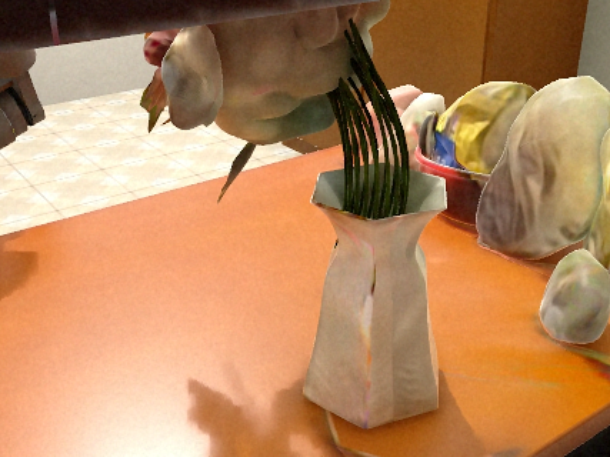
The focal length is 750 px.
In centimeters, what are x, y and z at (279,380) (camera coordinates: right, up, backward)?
(-2.1, -12.2, -59.6)

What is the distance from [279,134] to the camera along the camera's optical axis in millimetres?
522

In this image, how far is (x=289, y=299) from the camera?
0.71 m

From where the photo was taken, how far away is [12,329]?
0.66 metres

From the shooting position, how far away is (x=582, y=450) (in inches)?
23.09

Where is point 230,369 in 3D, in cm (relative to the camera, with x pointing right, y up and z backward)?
(-6.1, -11.5, -60.9)

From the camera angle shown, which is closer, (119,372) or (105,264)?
(119,372)

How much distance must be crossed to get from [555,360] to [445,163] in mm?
315

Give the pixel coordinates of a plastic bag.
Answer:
(557,149)

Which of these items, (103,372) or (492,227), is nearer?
(103,372)

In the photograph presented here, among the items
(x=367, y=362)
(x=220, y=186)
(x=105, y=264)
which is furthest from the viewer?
(x=220, y=186)

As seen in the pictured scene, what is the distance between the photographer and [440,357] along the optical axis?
24.46 inches

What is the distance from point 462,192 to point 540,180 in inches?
4.30

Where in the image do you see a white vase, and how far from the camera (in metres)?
(372,310), 0.517 metres

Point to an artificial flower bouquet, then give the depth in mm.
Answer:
(257,66), 450 mm

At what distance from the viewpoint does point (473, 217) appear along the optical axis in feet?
2.74

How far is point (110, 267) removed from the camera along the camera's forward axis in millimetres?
764

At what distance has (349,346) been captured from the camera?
537 mm

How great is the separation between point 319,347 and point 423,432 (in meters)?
0.10

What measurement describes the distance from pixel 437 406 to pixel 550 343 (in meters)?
0.14
